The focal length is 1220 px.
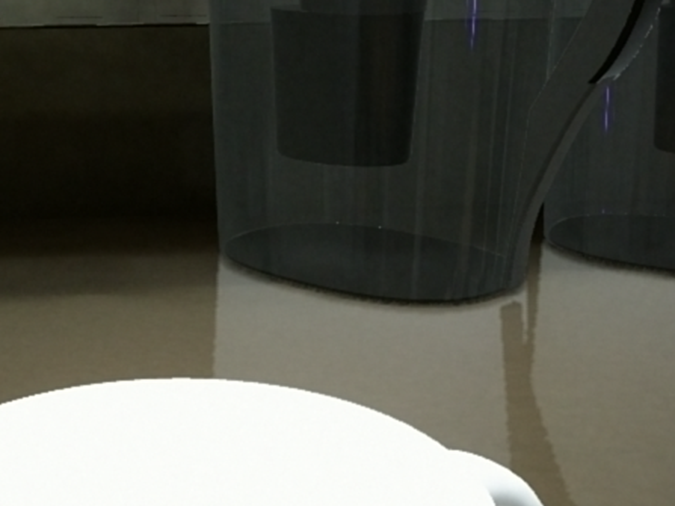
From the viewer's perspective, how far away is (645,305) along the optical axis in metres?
0.550

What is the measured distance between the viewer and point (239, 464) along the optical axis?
0.170m

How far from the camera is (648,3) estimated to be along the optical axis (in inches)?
19.16

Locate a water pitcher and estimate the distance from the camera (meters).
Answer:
[379, 109], 0.515 meters

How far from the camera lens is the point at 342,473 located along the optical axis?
0.553ft

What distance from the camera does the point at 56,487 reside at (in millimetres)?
161

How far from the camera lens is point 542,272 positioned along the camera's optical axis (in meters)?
0.593

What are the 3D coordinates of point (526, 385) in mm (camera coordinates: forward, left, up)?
(455, -67, -47)

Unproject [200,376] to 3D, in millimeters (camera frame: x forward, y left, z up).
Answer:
(451, 51, -46)

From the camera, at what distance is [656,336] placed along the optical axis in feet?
1.681

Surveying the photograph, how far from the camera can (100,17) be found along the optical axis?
64.9 centimetres
